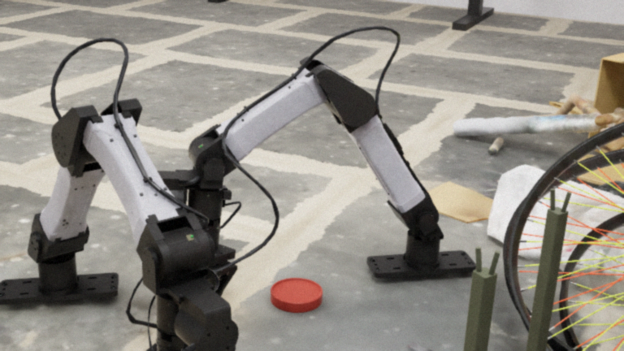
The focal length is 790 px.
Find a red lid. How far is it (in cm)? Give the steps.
Location: (303, 295)
Edges: (270, 295), (322, 295)
Size in pixels = 322 - 270 = 52 px
Physical size ~ 9.0 cm
Depth = focal length * physical size / size in pixels = 790 * 9.0 / 52 = 136.7 cm
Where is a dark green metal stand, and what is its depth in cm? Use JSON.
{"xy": [544, 308], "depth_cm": 96.8}
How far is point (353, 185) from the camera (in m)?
1.924
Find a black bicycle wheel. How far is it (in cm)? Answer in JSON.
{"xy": [543, 180], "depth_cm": 135.3}
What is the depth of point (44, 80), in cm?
274.7
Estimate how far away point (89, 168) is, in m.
1.149
